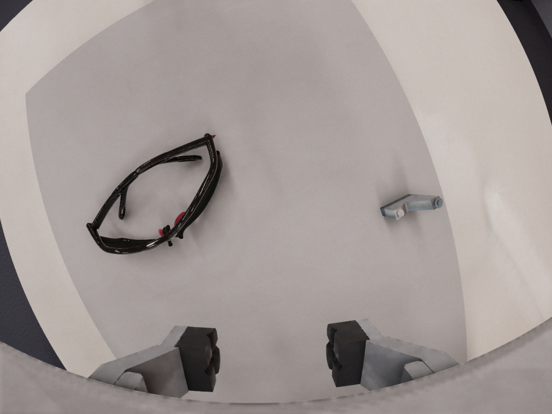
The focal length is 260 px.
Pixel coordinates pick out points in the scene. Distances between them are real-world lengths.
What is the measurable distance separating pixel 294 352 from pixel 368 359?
0.181 m

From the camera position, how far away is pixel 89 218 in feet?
0.670

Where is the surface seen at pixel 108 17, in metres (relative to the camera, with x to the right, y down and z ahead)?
(-0.188, -0.212, 0.191)

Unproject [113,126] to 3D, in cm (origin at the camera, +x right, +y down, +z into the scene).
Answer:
(-15.0, -7.5, 19.9)

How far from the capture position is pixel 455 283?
0.728ft

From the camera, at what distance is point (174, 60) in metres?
0.197

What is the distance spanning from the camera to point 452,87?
210 millimetres

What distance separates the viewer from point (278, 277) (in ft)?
0.702

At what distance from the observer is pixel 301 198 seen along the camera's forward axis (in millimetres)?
210

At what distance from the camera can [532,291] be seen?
23.5cm

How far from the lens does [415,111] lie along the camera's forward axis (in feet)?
0.692

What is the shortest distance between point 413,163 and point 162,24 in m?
0.276

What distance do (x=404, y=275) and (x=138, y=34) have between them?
1.154 ft

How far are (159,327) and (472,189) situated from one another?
1.143 feet

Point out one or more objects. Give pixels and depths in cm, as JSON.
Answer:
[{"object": "small grey bracket", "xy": [421, 203], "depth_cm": 17.7}]
